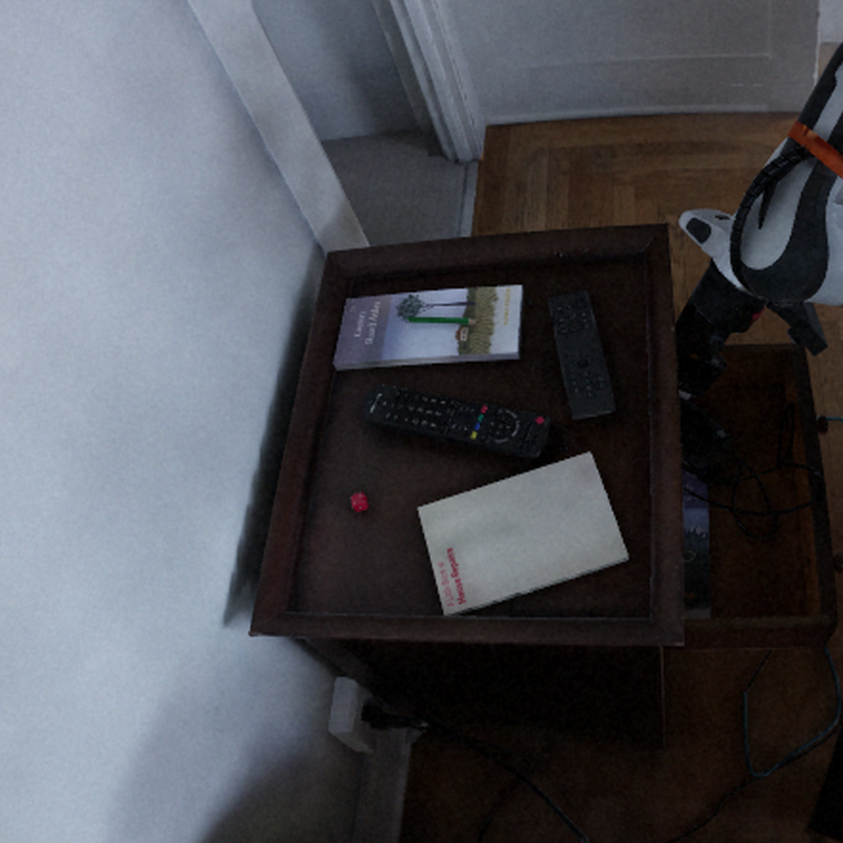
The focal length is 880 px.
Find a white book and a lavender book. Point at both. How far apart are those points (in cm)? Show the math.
White book: pixel (465, 532), depth ≈ 87.7 cm
Lavender book: pixel (383, 333), depth ≈ 101.0 cm
Gap in the image plane ≈ 24.8 cm
Depth gap = 101.0 - 87.7 = 13.3 cm
Total distance = √(gap in the image plane² + depth gap²) = √(24.8² + 13.3²) = 28.1 cm
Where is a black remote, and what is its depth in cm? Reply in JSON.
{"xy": [532, 432], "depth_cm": 88.9}
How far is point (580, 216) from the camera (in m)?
1.891
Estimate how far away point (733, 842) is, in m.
1.276
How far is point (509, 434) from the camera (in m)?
0.895
